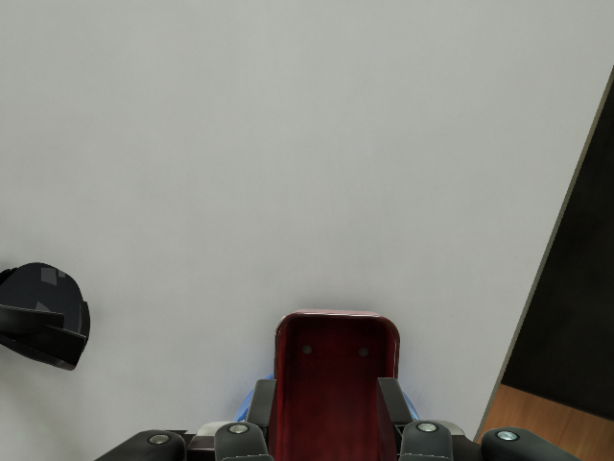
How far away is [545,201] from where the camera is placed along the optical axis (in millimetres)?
293

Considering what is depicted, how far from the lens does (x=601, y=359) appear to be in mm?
517

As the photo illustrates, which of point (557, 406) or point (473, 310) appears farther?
point (557, 406)

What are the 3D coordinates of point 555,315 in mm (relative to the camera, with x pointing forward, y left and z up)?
(514, -198, -67)

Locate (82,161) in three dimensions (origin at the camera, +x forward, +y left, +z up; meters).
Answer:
(0.298, 0.104, 0.032)

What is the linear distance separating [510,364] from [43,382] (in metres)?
0.359

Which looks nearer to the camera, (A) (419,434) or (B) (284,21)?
(A) (419,434)

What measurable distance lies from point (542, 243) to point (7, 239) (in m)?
0.248

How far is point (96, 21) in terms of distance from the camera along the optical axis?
290 millimetres

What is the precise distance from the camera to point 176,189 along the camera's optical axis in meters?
0.298

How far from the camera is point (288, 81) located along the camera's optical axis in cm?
29.0

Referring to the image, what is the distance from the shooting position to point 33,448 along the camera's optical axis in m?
0.315

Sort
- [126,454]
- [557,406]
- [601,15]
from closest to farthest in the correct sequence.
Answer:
[126,454] < [601,15] < [557,406]

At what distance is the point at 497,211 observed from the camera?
11.60 inches

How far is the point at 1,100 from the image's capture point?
29.5 cm

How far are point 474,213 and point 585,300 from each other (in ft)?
0.877

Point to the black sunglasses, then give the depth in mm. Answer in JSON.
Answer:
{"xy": [41, 296], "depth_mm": 300}

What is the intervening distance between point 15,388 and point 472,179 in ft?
0.781
